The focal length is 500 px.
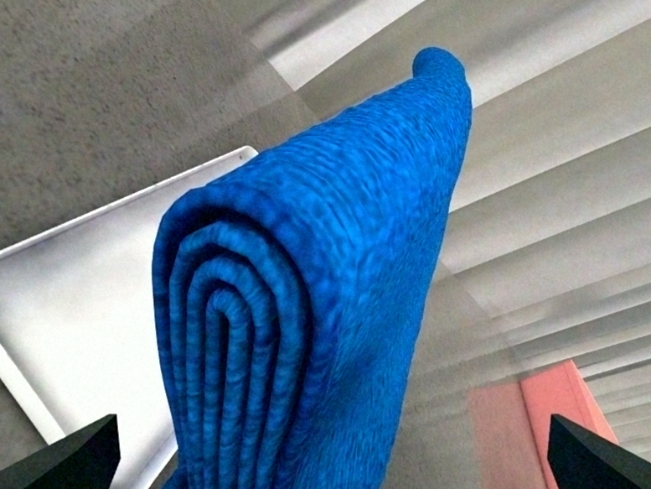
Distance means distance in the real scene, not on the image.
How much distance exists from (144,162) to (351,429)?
0.725ft

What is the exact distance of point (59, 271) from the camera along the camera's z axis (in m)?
0.21

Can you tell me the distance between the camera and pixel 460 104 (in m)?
0.17

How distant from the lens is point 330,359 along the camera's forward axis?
0.229 feet

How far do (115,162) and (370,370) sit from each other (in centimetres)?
20.5

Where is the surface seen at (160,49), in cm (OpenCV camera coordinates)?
(-11.4, -13.6, 34.0)

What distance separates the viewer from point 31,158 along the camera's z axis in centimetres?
22.0

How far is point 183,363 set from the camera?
82 millimetres

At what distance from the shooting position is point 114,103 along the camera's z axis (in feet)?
0.91

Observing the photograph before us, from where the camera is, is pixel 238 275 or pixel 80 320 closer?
pixel 238 275

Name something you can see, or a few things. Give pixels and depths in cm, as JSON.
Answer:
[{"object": "blue towel", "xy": [277, 444], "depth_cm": 7.9}]

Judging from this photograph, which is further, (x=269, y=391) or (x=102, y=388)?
(x=102, y=388)

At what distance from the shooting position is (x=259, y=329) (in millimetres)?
69

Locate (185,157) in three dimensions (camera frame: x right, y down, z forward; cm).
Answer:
(-8.9, -5.6, 31.7)

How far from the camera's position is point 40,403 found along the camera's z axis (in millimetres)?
173

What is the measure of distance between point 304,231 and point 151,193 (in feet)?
0.75

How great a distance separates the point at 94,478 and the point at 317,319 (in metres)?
0.06

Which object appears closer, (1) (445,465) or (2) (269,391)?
(2) (269,391)
